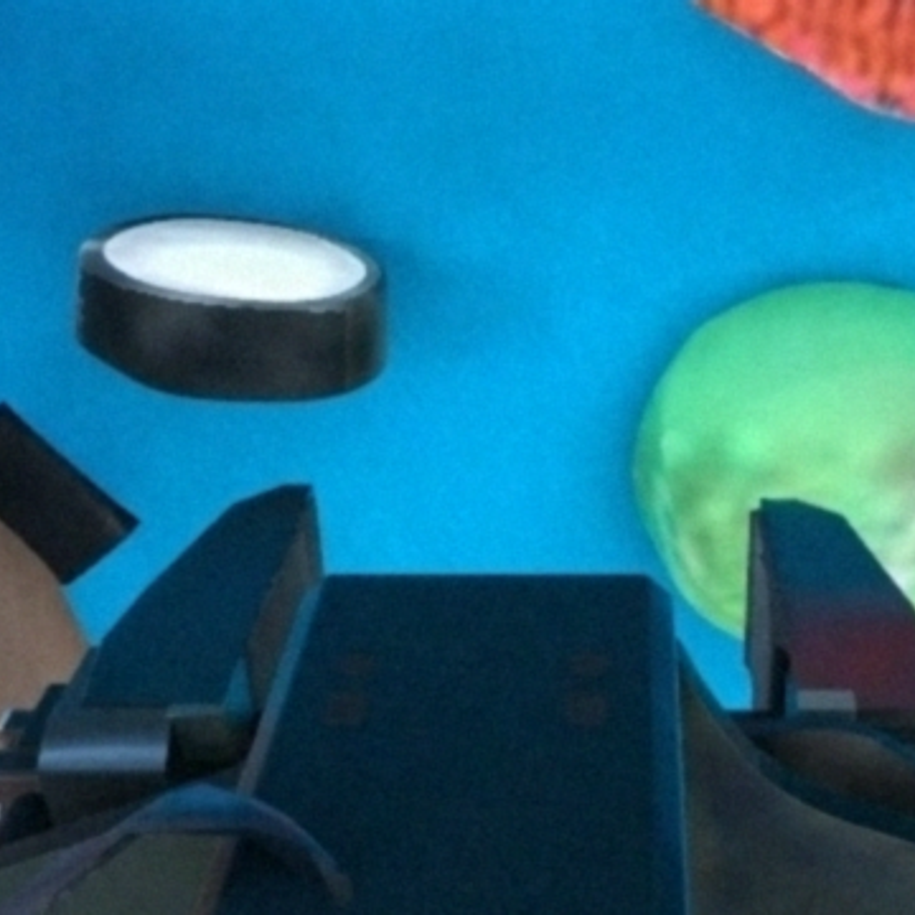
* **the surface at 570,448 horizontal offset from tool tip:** 0.1 cm to the right
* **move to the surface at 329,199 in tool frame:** 3.4 cm to the left, 2.7 cm up, 5.9 cm forward
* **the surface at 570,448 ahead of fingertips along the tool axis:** 5.9 cm
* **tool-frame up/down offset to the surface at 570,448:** 1.4 cm down
